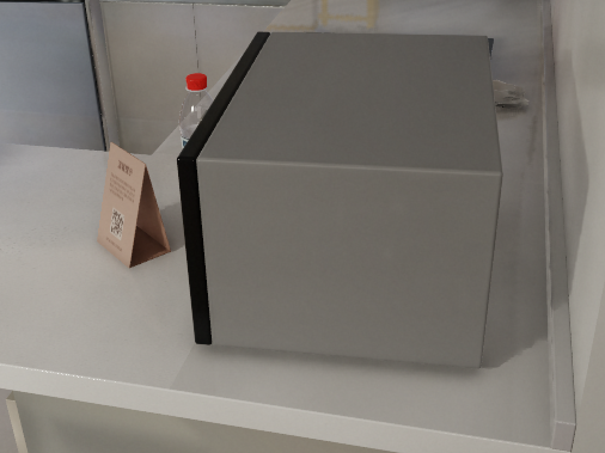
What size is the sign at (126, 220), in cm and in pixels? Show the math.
Physical size ~ 16.1 cm
Edges: (108, 157), (139, 263)
Size in the image = sqrt((139 - 108)**2 + (263 - 157)**2) = 110 px
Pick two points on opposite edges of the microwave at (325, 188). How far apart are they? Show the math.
Physical size ~ 33.8 cm
Edges: (178, 175), (499, 204)
Size in the image = sqrt((499 - 178)**2 + (204 - 175)**2) = 322 px
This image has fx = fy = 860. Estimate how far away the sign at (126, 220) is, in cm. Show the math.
Depth = focal length * physical size / size in the image = 860 * 16.1 / 110 = 125.9 cm
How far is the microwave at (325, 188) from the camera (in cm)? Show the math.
Depth = focal length * physical size / size in the image = 860 * 33.8 / 322 = 90.3 cm
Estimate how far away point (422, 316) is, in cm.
95.8
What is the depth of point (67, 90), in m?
2.907
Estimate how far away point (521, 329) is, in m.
1.060
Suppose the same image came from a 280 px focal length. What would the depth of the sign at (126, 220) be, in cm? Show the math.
Depth = focal length * physical size / size in the image = 280 * 16.1 / 110 = 41.0 cm
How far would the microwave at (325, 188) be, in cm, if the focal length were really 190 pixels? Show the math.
Depth = focal length * physical size / size in the image = 190 * 33.8 / 322 = 19.9 cm
